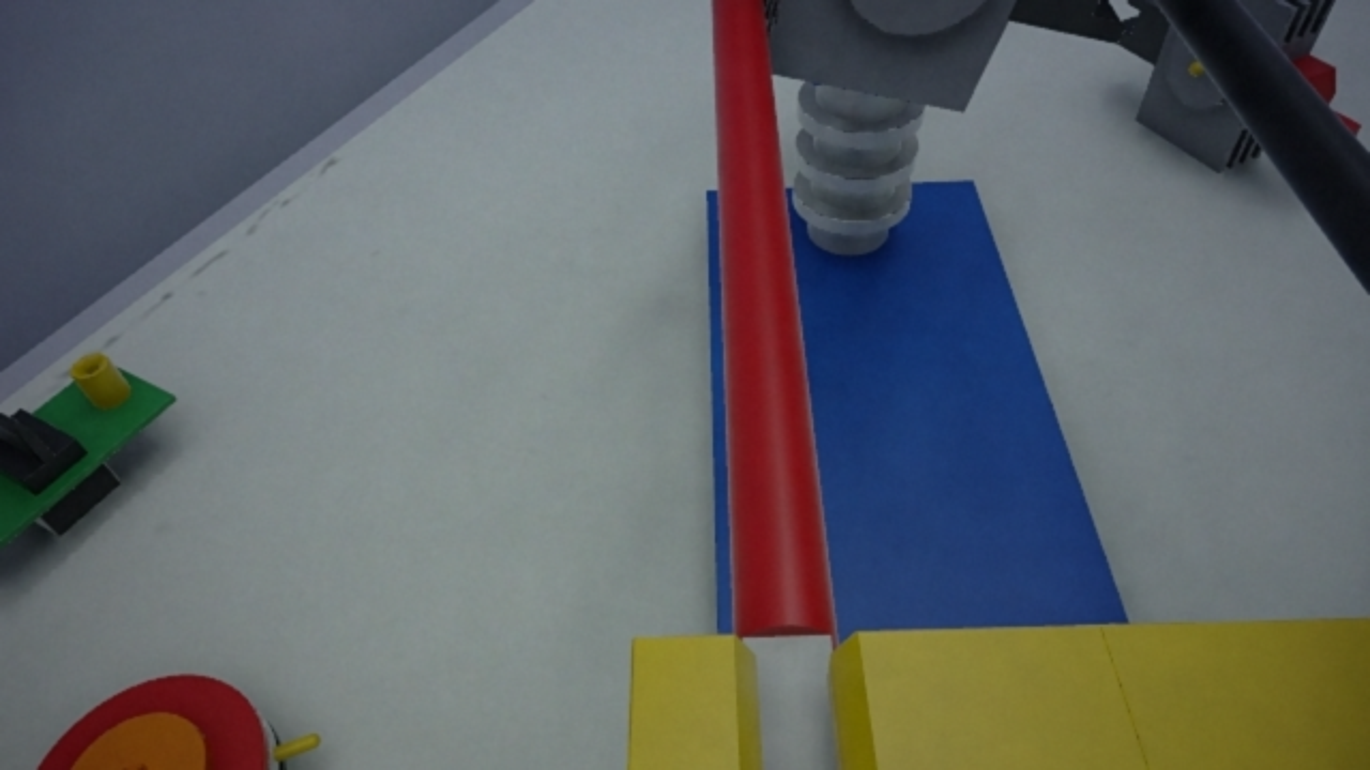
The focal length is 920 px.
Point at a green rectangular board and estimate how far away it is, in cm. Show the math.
Pixel: (61, 448)
Endpoints: (34, 411), (108, 496)
Size in the image = √((108 − 34)² + (496 − 411)²) = 113 px
True size ≈ 3.9 cm
Distance = focal length × true size / size in the image = 920 × 3.9 / 113 = 31.8 cm
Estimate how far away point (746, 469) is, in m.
0.117
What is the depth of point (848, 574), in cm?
28.3
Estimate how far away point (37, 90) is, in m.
0.401
